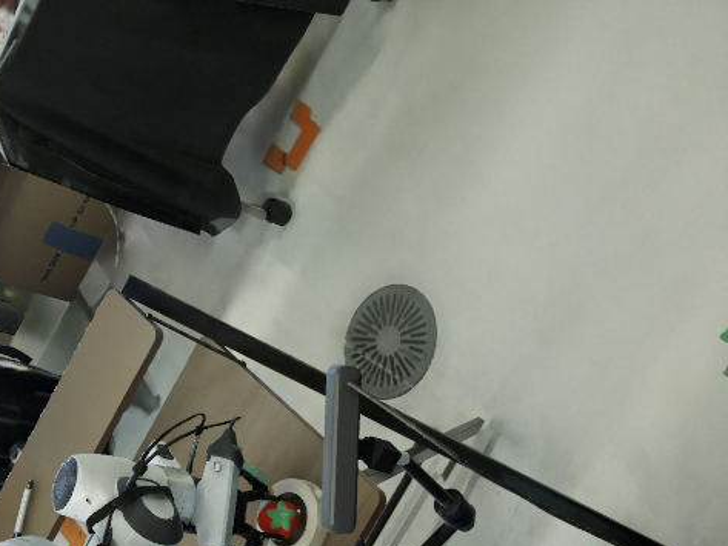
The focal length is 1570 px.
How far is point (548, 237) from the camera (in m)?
2.859
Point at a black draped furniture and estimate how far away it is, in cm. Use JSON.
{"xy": [153, 77], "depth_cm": 294.3}
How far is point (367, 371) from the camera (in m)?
3.084
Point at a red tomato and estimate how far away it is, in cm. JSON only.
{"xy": [276, 514], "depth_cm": 212.4}
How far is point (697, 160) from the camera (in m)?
2.682
